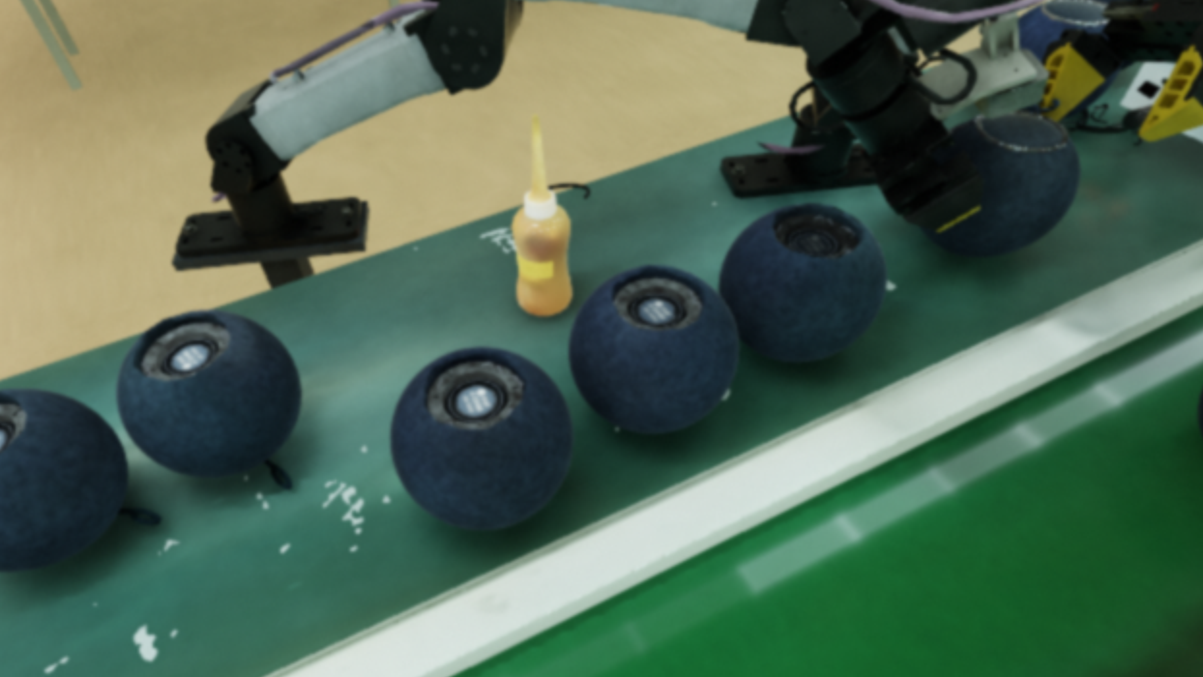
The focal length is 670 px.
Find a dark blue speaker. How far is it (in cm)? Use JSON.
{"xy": [182, 414], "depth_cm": 46.4}
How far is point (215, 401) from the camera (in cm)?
46.9
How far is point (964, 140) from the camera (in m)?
0.604
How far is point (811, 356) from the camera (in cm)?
54.8
